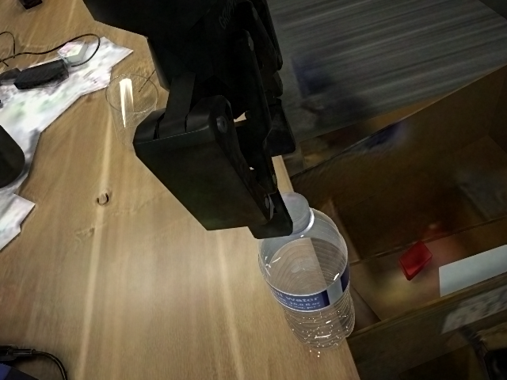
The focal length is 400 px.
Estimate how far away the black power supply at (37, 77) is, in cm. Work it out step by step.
Real size ≈ 12.6 cm
Opposite edges: (14, 84), (68, 69)
Apparent size = √((68 - 14)² + (84 - 69)²) = 56 px
Depth = focal length · real size / apparent size = 400 · 12.6 / 56 = 90.0 cm
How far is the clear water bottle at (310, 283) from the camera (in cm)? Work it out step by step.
Real size ≈ 6.2 cm
Opposite edges: (277, 300), (349, 264)
Apparent size = √((349 - 277)² + (300 - 264)²) = 80 px
Depth = focal length · real size / apparent size = 400 · 6.2 / 80 = 31.0 cm
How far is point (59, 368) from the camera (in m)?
0.437
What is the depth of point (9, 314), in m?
0.500
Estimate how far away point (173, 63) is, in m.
0.133
